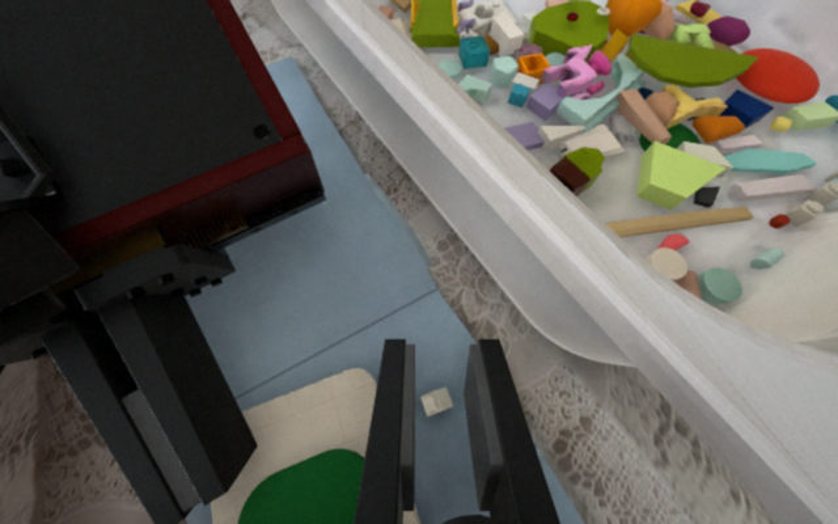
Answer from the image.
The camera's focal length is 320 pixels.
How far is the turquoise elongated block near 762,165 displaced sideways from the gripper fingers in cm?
Right 18.0 cm.
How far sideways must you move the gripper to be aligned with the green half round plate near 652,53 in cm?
Right 13.2 cm.
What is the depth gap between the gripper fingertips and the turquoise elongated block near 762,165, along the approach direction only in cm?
10.3 cm.
